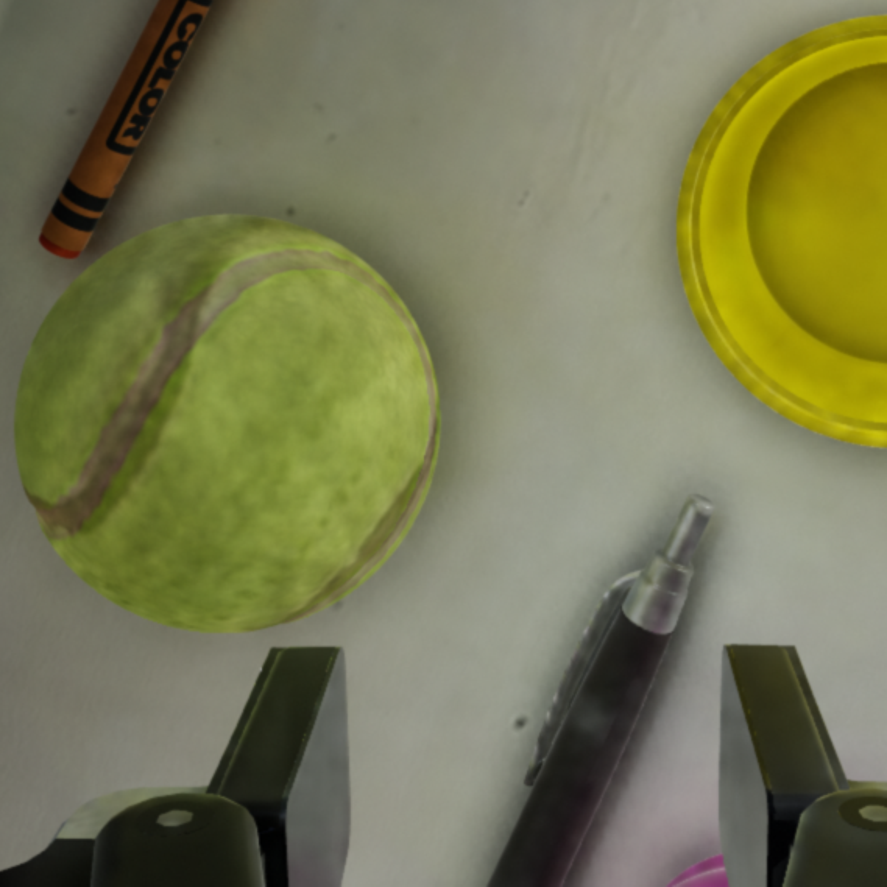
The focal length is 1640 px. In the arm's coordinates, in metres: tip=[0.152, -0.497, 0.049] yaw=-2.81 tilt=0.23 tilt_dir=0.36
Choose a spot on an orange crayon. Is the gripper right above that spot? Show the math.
Orange crayon: at (176, 21)
Spot straight below the gripper: (692, 471)
Gap right in the picture: about -0.085 m
Gap up in the picture: about 0.074 m
Picture right, in the arm's axes = (cos(yaw), sin(yaw)) = (cos(-2.81), sin(-2.81)) = (-0.946, -0.326)
Picture up, in the arm's axes = (-sin(yaw), cos(yaw)) = (0.326, -0.946)
Move = gap right * picture right + gap up * picture up = -0.085 * (-0.946, -0.326) + 0.074 * (0.326, -0.946) = (0.105, -0.042) m
New position = tip + move = (0.152, -0.497) + (0.105, -0.042) = (0.257, -0.539) m
Distance to move = sqrt(0.105^2 + (-0.042)^2) = 0.113 m
Lined up (within 0.02 m)? 0.113 >= 0.02, so no
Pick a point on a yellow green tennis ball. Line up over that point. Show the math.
Yellow green tennis ball: at (282, 357)
Spot straight below the gripper: (692, 471)
Gap right in the picture: about -0.048 m
Gap up in the picture: about 0.028 m
Picture right, in the arm's axes = (cos(yaw), sin(yaw)) = (cos(-2.81), sin(-2.81)) = (-0.946, -0.326)
Picture up, in the arm's axes = (-sin(yaw), cos(yaw)) = (0.326, -0.946)
Move = gap right * picture right + gap up * picture up = -0.048 * (-0.946, -0.326) + 0.028 * (0.326, -0.946) = (0.055, -0.011) m
New position = tip + move = (0.152, -0.497) + (0.055, -0.011) = (0.207, -0.508) m
Distance to move = sqrt(0.055^2 + (-0.011)^2) = 0.056 m
Lined up before moving (within 0.02 m)? 0.056 >= 0.02, so no
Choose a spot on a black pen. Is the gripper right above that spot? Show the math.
Black pen: at (580, 763)
Spot straight below the gripper: (692, 471)
Gap right in the picture: about -0.016 m
Gap up in the picture: about -0.046 m
Picture right, in the arm's axes = (cos(yaw), sin(yaw)) = (cos(-2.81), sin(-2.81)) = (-0.946, -0.326)
Picture up, in the arm's axes = (-sin(yaw), cos(yaw)) = (0.326, -0.946)
Move = gap right * picture right + gap up * picture up = -0.016 * (-0.946, -0.326) + (-0.046) * (0.326, -0.946) = (0.000, 0.049) m
New position = tip + move = (0.152, -0.497) + (0.000, 0.049) = (0.152, -0.448) m
Distance to move = sqrt(0.000^2 + 0.049^2) = 0.049 m
Lined up (within 0.02 m)? 0.049 >= 0.02, so no
